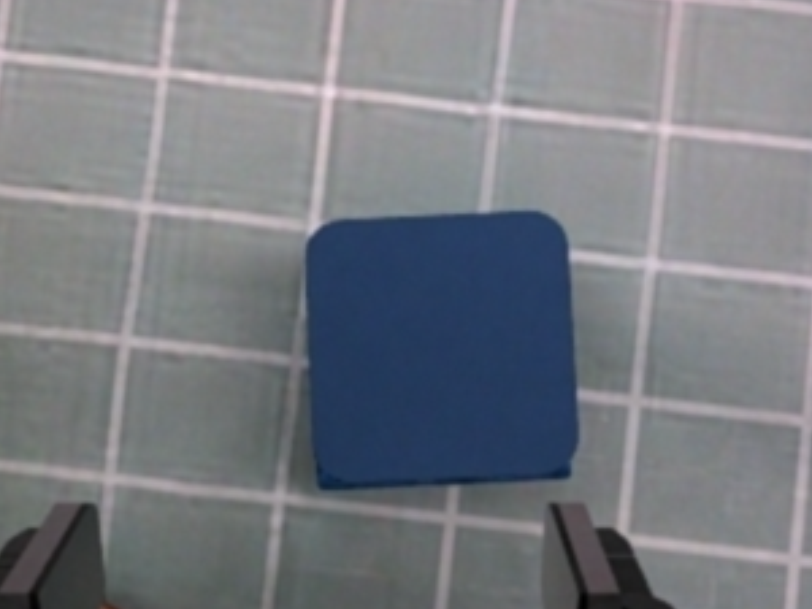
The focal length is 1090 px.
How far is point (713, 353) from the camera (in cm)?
30.7
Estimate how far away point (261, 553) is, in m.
0.306
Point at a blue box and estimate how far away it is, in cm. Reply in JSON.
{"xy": [426, 334], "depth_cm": 25.2}
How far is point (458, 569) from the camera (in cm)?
30.5
